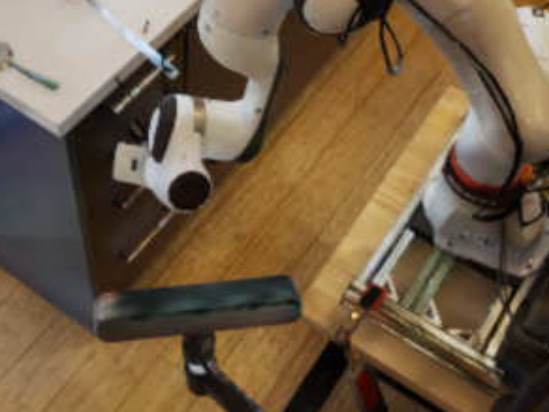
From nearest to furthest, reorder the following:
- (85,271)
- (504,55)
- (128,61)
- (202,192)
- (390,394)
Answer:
(504,55) < (202,192) < (128,61) < (85,271) < (390,394)

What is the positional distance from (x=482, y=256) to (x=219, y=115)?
0.493 m

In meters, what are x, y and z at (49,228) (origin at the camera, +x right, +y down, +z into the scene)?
(-0.475, 0.048, 1.755)

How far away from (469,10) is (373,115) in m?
1.554

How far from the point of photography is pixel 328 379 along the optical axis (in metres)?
1.967

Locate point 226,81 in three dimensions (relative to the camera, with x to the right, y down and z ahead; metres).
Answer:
(-0.110, -0.284, 1.897)

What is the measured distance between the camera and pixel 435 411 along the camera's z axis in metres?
1.957

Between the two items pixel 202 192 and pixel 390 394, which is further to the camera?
pixel 390 394

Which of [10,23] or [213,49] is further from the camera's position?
[10,23]

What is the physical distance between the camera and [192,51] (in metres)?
1.648

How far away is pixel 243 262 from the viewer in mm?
2264

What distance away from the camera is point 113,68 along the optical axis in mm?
1398

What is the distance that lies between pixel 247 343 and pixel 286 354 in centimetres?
10.3

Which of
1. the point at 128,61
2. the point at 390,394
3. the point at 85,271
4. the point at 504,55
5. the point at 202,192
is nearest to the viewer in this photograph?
the point at 504,55

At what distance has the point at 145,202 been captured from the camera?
1.876 meters

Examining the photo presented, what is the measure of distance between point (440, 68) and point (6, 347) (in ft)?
5.189

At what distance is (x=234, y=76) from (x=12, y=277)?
80.6 centimetres

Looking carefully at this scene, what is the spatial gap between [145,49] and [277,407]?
101.4cm

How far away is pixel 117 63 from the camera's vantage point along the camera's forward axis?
1.405 metres

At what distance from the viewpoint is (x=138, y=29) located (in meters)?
1.452

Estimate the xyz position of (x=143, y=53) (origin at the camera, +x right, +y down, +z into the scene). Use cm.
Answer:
(-22.6, -26.3, 142.0)

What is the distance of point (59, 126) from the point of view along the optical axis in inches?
52.31

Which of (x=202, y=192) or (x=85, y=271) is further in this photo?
(x=85, y=271)
